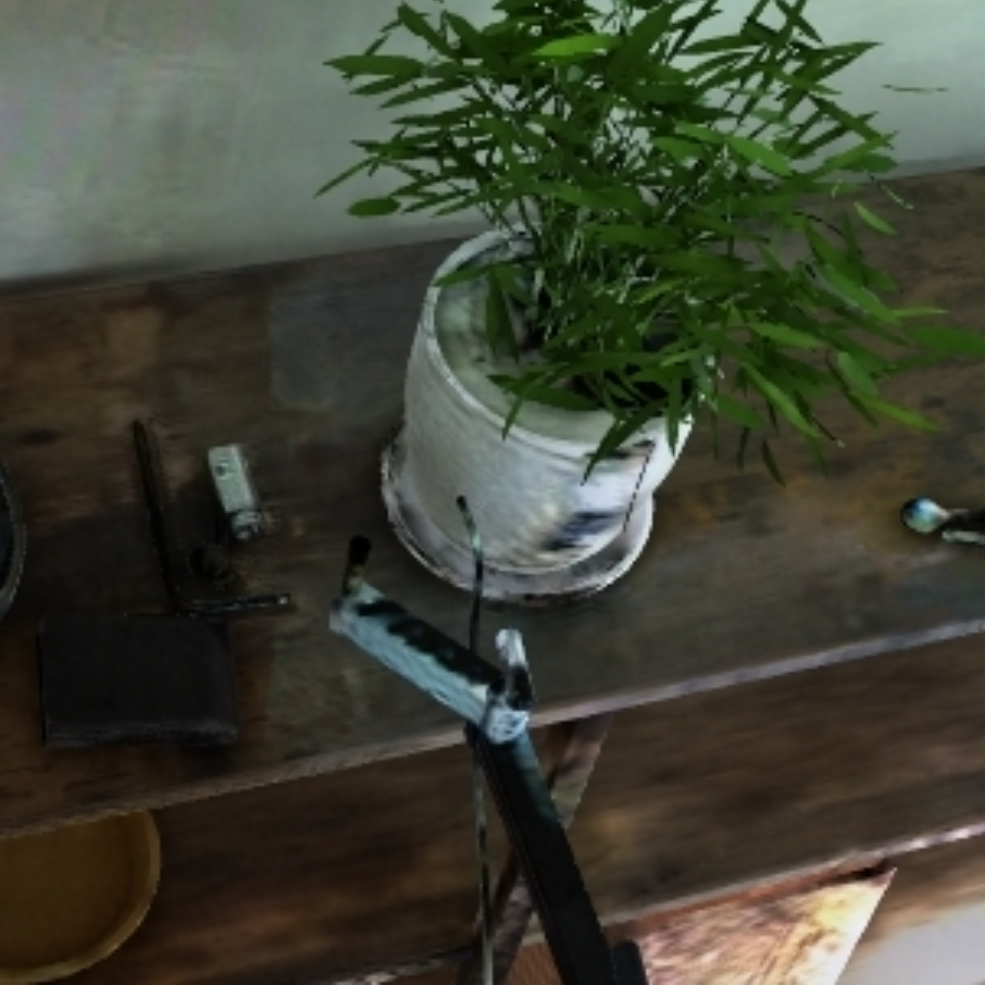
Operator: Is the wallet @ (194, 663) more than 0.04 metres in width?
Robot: Yep
